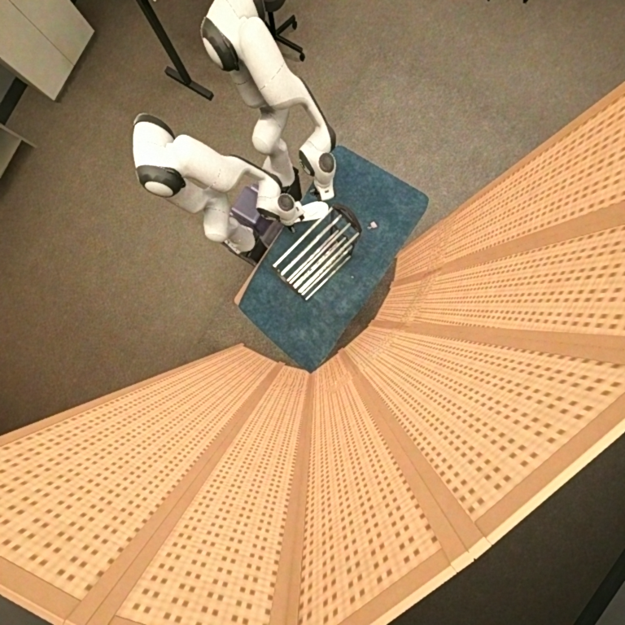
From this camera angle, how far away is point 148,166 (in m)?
0.530

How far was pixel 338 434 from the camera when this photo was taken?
0.773m

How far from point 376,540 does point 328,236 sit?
1.299 m

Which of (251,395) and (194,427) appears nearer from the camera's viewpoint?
(194,427)

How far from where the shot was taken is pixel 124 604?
0.353 meters

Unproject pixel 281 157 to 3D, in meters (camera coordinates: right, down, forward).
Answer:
(-0.168, -0.852, 1.023)

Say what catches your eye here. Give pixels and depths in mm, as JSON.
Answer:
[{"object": "shoe rack", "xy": [337, 208], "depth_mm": 840}]

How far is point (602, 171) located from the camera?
497 mm

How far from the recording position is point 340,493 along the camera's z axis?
0.538m

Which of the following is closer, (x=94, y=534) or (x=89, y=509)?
(x=94, y=534)

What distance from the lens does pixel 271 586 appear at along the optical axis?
418 millimetres

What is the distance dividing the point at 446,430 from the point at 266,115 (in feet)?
4.481

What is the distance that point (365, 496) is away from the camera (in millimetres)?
481

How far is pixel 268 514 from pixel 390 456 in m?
0.404

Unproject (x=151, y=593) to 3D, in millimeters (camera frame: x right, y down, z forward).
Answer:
(-321, 562, 372)

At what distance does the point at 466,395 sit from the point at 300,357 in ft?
2.920

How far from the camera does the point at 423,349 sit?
2.779ft

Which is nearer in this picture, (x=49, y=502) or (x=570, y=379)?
(x=570, y=379)
